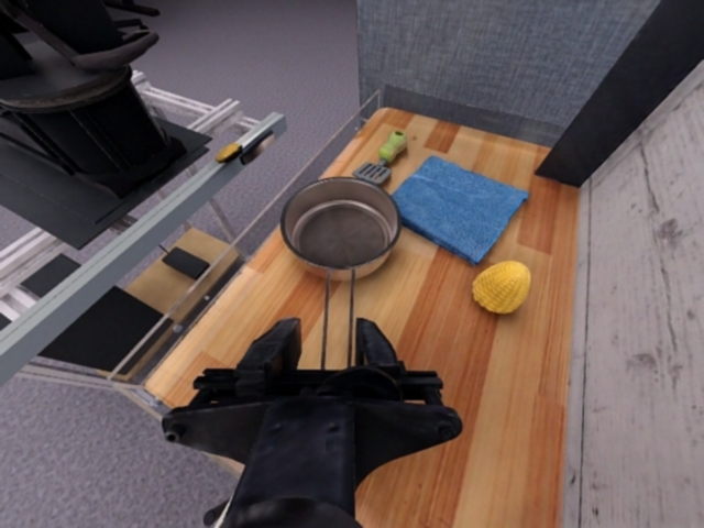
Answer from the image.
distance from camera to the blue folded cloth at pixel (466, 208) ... 25cm
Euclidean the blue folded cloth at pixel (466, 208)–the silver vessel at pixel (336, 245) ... 13cm
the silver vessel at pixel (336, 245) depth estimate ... 23cm
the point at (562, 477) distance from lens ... 15cm
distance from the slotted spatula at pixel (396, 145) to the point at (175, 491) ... 86cm
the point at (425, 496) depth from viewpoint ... 14cm
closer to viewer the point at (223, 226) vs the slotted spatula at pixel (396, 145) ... the slotted spatula at pixel (396, 145)
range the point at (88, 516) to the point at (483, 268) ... 96cm
